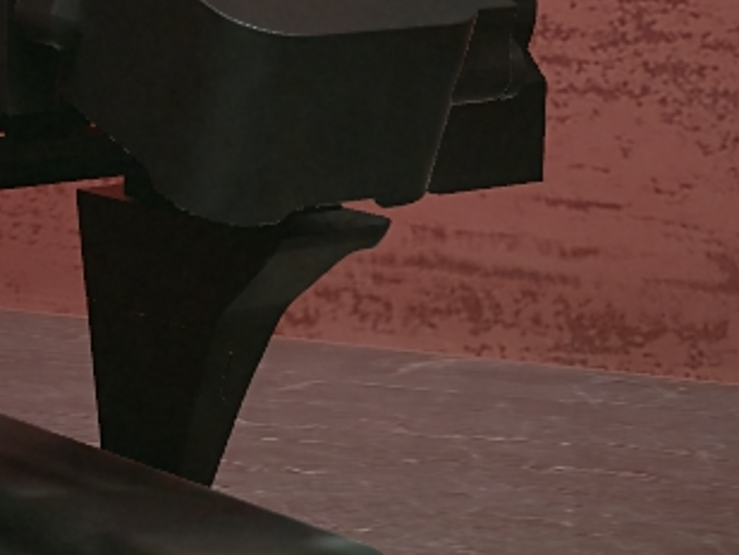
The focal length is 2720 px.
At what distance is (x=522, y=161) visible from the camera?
494 mm

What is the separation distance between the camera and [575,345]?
3.752 ft

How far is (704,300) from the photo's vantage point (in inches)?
44.46

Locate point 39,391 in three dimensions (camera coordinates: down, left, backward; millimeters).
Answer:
(42, 123, -1014)

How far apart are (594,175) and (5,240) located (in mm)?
257

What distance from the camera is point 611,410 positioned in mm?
1048

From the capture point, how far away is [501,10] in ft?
1.36

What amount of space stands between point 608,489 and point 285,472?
111 mm

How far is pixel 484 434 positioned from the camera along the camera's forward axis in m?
1.00

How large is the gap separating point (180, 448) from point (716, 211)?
667 mm

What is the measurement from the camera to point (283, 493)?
0.90 m

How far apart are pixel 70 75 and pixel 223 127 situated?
0.116ft

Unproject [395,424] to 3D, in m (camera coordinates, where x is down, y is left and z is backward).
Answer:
(0.054, -0.010, -1.002)

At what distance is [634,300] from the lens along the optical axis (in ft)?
3.72
